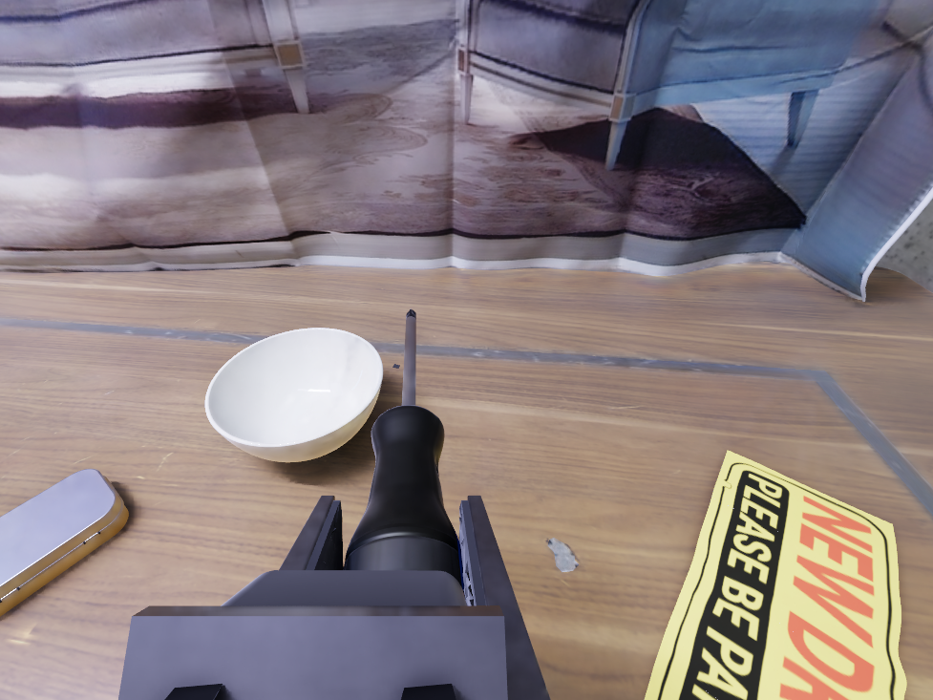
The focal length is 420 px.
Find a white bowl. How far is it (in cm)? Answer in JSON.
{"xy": [256, 401], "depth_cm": 37.9}
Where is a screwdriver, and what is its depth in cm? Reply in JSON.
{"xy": [422, 543], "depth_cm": 10.7}
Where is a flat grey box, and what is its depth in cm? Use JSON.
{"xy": [90, 501], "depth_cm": 30.4}
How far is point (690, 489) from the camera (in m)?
0.322
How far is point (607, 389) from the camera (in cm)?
41.4
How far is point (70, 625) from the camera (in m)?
0.261
